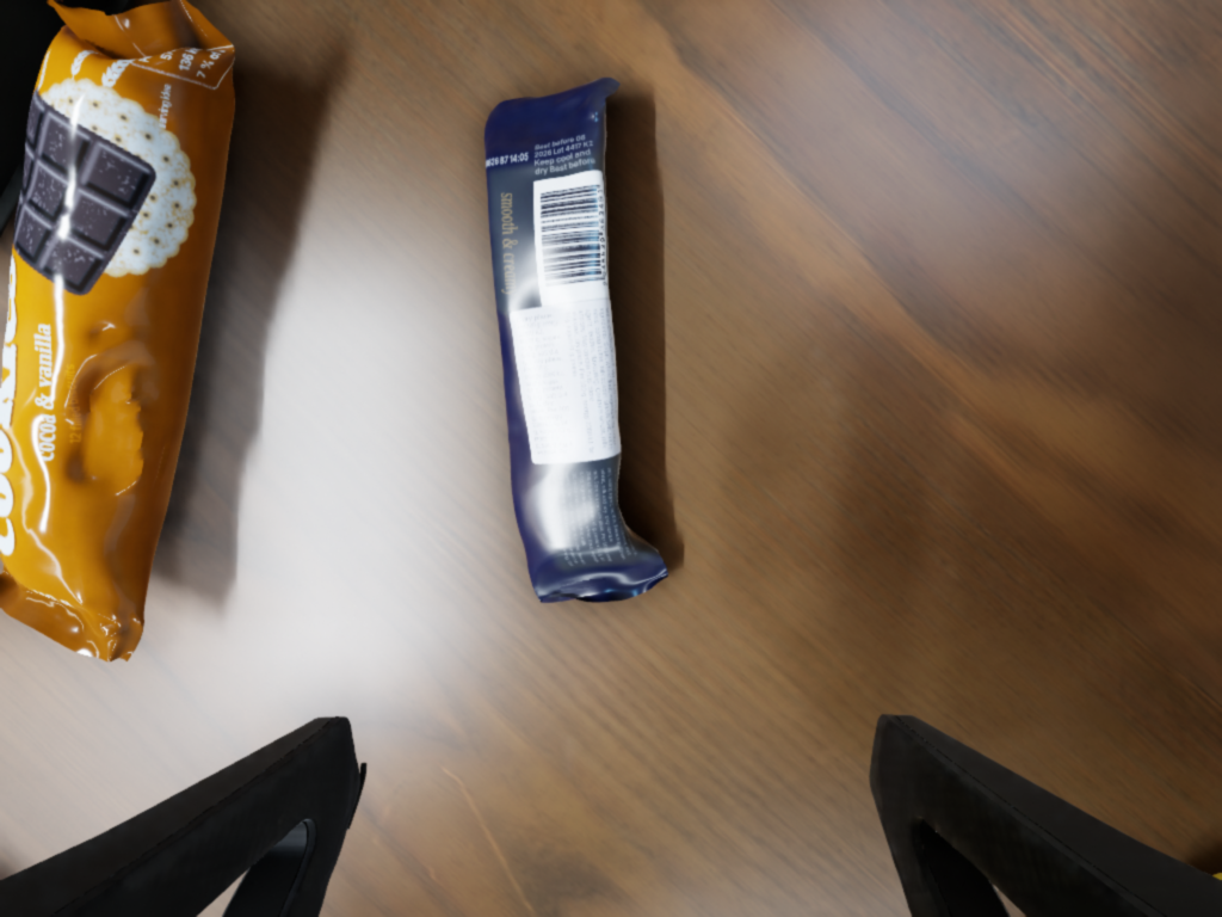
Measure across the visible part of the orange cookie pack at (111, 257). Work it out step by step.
Actual size ~ 18.2 cm
Edges: (58, 643), (146, 4)
Size in pixels = sqrt((146 - 58)**2 + (643 - 4)**2) = 645 px
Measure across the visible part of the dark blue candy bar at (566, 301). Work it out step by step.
Actual size ~ 14.1 cm
Edges: (547, 95), (596, 602)
Size in pixels = sqrt((596 - 547)**2 + (602 - 95)**2) = 509 px
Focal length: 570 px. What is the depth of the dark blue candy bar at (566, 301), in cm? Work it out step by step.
Distance = focal length * actual size / size in pixels = 570 * 14.1 / 509 = 15.8 cm
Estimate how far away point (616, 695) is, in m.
0.185
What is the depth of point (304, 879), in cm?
7.4
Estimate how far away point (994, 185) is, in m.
0.152
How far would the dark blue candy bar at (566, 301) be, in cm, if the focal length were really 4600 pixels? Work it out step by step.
Distance = focal length * actual size / size in pixels = 4600 * 14.1 / 509 = 127.4 cm
